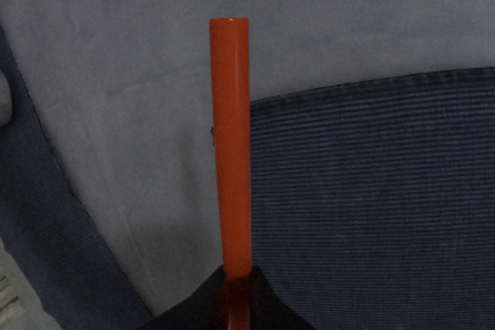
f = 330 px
**Question:** Project the fingertip-to-placemat at (20, 203) vector onto the approach axis: how long is it?
A) 537 mm B) 252 mm C) 1142 mm D) 119 mm
**Answer:** B

**Question:** Does aligning the hand with the placemat at (20, 203) involve moving right?
A) Yes B) No
**Answer:** B

